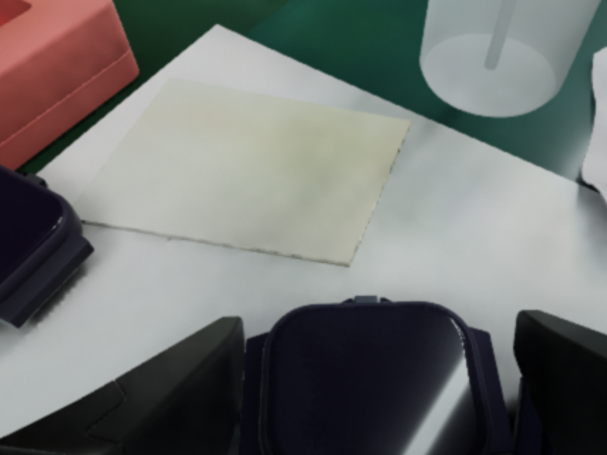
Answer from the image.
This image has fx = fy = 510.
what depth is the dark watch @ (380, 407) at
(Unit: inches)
4.3 in
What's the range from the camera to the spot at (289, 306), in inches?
5.6 in
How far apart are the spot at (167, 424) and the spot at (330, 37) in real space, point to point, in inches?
7.5 in
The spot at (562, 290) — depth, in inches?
5.5 in
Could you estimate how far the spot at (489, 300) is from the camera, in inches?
5.5 in
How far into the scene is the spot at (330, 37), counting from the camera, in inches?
8.7 in
